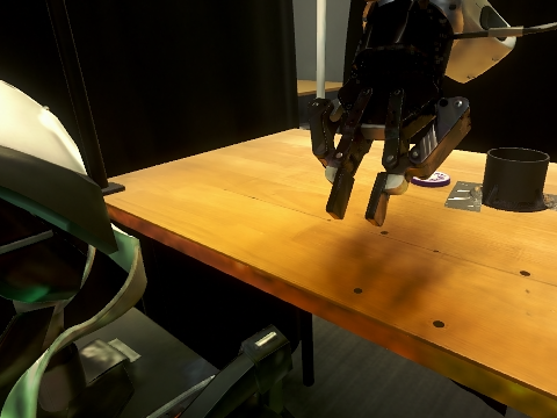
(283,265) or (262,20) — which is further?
(262,20)

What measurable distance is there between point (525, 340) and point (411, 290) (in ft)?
0.333

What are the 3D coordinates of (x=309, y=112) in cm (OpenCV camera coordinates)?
(2.7, -8.3, 33.8)

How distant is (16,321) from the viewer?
0.232 meters

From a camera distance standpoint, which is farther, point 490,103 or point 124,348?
point 490,103

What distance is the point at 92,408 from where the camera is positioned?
0.292 metres

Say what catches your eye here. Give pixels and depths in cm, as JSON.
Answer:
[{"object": "dark cylindrical holder", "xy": [510, 170], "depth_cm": 51.3}]

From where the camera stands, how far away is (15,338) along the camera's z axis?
0.235m

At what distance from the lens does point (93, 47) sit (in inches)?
28.90

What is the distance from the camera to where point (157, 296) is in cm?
79.7

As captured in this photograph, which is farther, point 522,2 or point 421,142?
point 522,2

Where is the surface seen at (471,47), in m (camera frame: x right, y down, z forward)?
(0.169, -0.141, 0.333)

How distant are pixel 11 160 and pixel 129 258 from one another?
0.068m

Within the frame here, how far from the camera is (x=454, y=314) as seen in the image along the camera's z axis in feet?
1.090

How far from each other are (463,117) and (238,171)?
52.7cm

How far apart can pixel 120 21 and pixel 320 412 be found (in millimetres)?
1184

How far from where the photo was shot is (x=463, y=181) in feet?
2.085

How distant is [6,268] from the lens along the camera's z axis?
20.0cm
